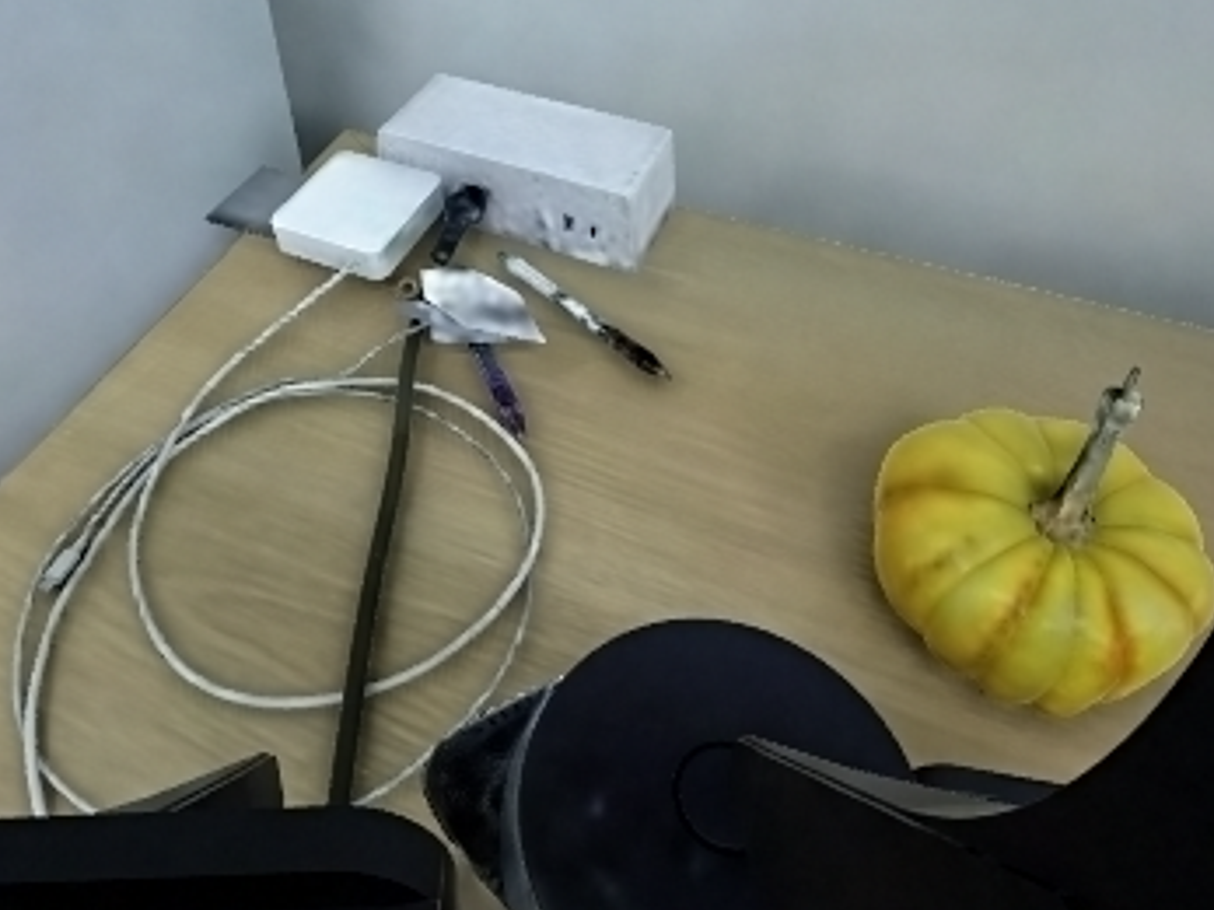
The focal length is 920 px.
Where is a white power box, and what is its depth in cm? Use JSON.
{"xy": [537, 166], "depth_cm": 54.5}
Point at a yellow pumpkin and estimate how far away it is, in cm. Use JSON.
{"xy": [1047, 593], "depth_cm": 34.0}
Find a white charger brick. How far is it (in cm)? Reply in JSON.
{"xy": [351, 211], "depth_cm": 55.2}
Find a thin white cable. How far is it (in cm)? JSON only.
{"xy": [68, 558], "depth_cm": 41.4}
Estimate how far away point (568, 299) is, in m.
0.53
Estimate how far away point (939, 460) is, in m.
0.39
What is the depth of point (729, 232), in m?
0.59
